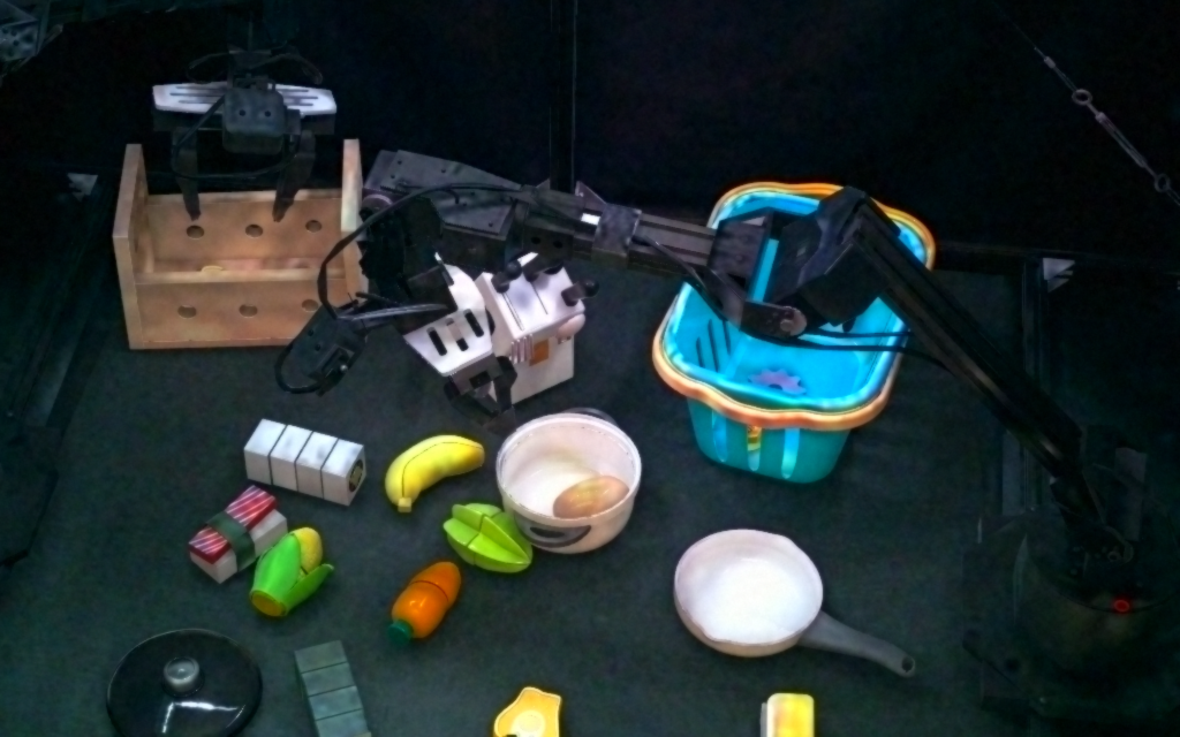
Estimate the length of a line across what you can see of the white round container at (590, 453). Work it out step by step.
Actual size ≈ 11.7 cm
Opposite edges: (502, 501), (640, 462)
Apparent size = √((640 − 502)² + (501 − 462)²) = 143 px
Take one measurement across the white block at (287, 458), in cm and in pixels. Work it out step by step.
Actual size ≈ 5.2 cm
Opposite edges: (280, 487), (295, 426)
Apparent size = √((295 − 280)² + (487 − 426)²) = 63 px
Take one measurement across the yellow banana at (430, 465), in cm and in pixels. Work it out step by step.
Actual size ≈ 8.5 cm
Opposite edges: (387, 494), (471, 440)
Apparent size = √((471 − 387)² + (494 − 440)²) = 100 px
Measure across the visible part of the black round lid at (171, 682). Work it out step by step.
Actual size ≈ 11.7 cm
Opposite edges: (108, 682), (262, 682)
Apparent size = 262 − 108 = 154 px
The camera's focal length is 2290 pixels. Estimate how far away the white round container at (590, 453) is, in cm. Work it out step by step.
Depth = focal length × actual size / apparent size = 2290 × 11.7 / 143 = 187.4 cm
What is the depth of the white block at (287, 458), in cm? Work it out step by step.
Depth = focal length × actual size / apparent size = 2290 × 5.2 / 63 = 189.0 cm
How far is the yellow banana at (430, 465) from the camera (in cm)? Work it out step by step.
Depth = focal length × actual size / apparent size = 2290 × 8.5 / 100 = 194.7 cm
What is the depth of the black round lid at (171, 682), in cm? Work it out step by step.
Depth = focal length × actual size / apparent size = 2290 × 11.7 / 154 = 174.0 cm
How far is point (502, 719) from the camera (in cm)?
170.2
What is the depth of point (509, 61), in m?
2.016
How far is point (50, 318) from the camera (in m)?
2.006
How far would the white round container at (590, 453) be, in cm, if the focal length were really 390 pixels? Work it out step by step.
Depth = focal length × actual size / apparent size = 390 × 11.7 / 143 = 31.9 cm
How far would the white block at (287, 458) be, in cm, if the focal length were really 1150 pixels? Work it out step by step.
Depth = focal length × actual size / apparent size = 1150 × 5.2 / 63 = 94.9 cm
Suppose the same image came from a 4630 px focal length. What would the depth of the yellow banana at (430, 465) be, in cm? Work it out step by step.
Depth = focal length × actual size / apparent size = 4630 × 8.5 / 100 = 393.6 cm
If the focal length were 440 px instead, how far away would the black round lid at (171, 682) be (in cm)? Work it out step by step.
Depth = focal length × actual size / apparent size = 440 × 11.7 / 154 = 33.4 cm
